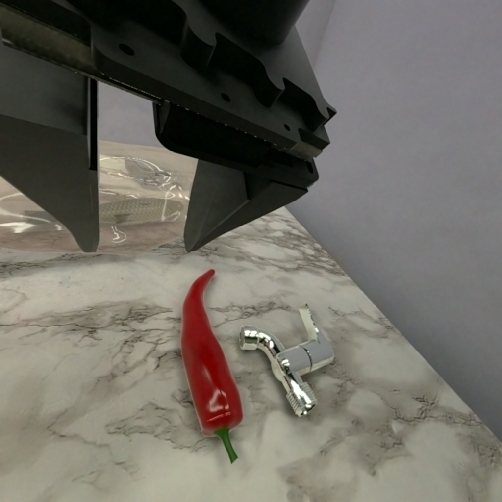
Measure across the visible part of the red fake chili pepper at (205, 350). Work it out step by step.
True size ≈ 13.9 cm
Endpoints: (192, 283), (226, 450)
Size in pixels = √((226 − 192)² + (450 − 283)²) = 170 px
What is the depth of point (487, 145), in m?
0.255
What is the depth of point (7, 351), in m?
0.157
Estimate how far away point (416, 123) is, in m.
0.329
